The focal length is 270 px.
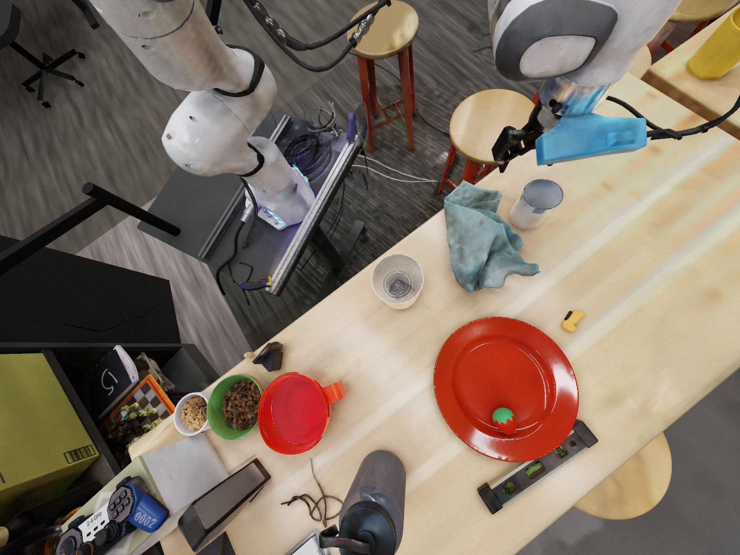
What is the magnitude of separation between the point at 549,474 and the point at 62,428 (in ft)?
4.416

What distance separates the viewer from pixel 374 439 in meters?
0.555

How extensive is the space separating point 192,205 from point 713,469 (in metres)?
2.366

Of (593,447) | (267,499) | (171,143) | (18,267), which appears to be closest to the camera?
(171,143)

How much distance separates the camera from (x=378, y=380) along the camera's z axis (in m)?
0.583

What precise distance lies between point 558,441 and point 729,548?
156.0 centimetres

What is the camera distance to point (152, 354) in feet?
4.929

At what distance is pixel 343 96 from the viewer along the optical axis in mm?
2043

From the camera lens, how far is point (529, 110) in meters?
1.048

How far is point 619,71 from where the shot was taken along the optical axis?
33.1 centimetres

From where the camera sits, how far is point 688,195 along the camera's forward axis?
587 mm

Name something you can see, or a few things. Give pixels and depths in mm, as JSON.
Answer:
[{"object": "red bowl", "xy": [280, 413], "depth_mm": 555}, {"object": "yellow cup", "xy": [709, 55], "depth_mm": 615}, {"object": "white cup", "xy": [526, 216], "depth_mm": 569}, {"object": "blue cloth", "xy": [483, 259], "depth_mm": 536}, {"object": "red plate", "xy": [487, 363], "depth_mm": 555}, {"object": "green bowl", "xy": [225, 432], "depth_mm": 554}]

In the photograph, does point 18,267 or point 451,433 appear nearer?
point 451,433

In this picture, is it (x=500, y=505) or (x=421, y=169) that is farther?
(x=421, y=169)

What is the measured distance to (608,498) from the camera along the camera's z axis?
72.8 centimetres

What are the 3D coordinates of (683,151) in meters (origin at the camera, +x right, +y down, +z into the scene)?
(0.697, -0.281, 0.612)

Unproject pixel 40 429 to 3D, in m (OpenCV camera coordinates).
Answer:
(-0.986, 0.454, 0.822)

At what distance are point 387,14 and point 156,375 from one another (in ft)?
6.602
